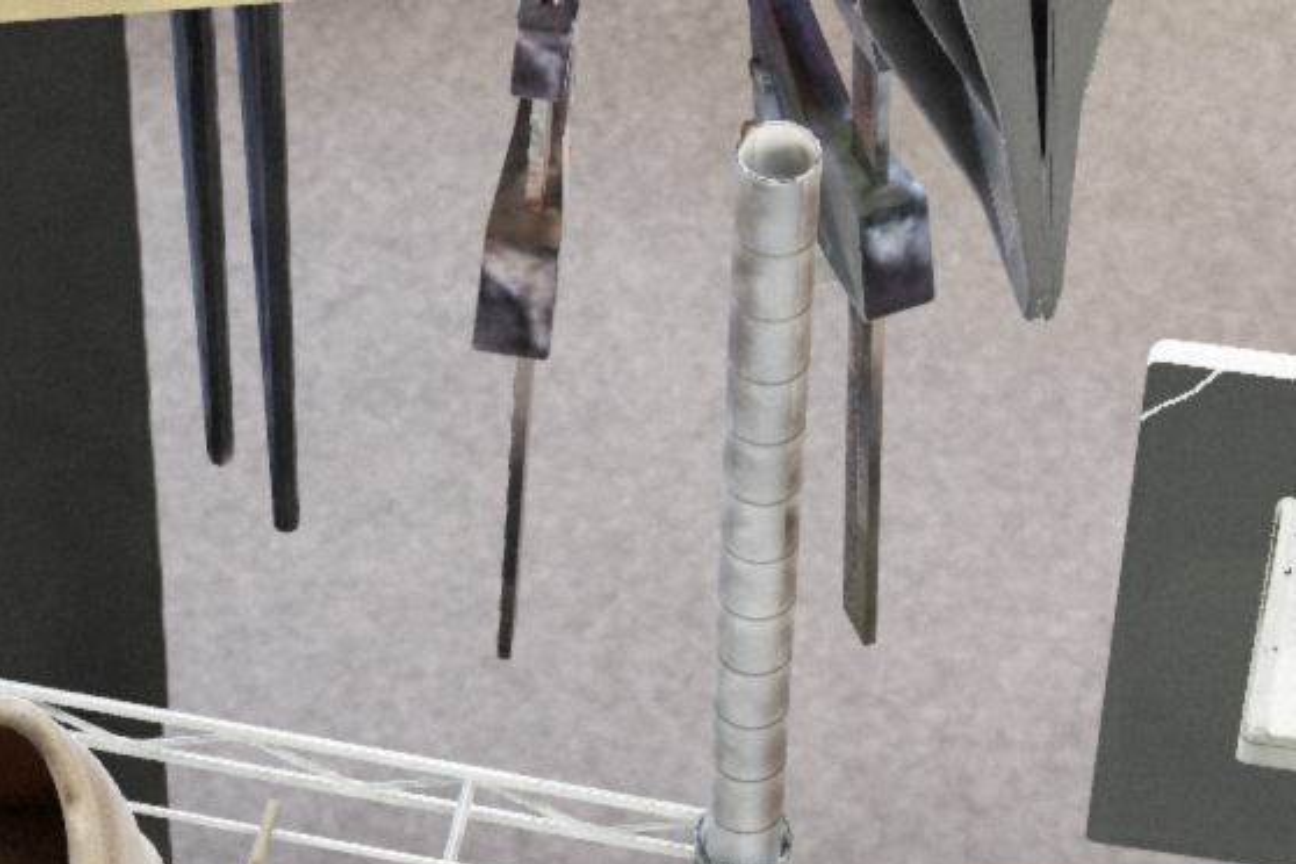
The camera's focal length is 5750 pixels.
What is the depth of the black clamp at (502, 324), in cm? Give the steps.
Physical span ≈ 2.3 cm
Opposite edges: (473, 321), (552, 331)
Apparent span = sqrt((552 - 473)^2 + (331 - 321)^2) = 80 px
Distance = focal length * physical span / apparent span = 5750 * 2.3 / 80 = 165.3 cm
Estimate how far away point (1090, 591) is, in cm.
248.9
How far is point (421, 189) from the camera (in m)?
2.631
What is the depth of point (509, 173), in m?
1.648
